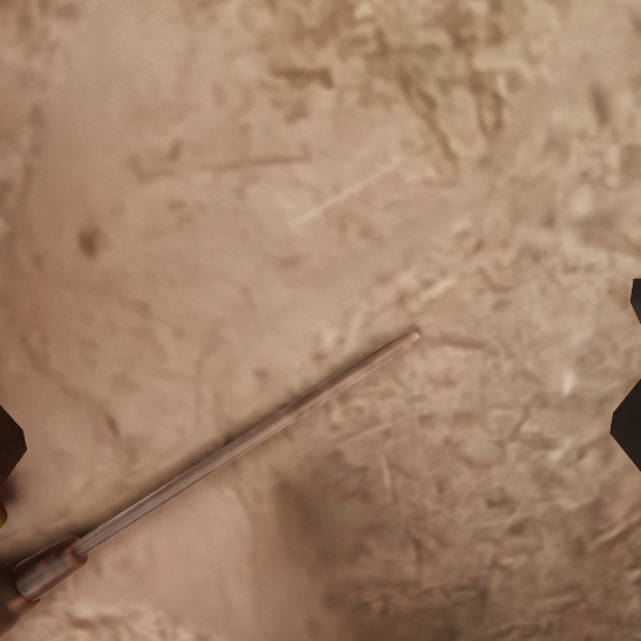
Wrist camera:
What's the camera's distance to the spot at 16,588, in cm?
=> 31.5
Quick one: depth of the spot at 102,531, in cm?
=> 31.9
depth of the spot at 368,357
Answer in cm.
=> 31.4
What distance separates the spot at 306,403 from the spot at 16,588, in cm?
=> 15.9
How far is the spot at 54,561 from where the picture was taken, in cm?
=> 31.5
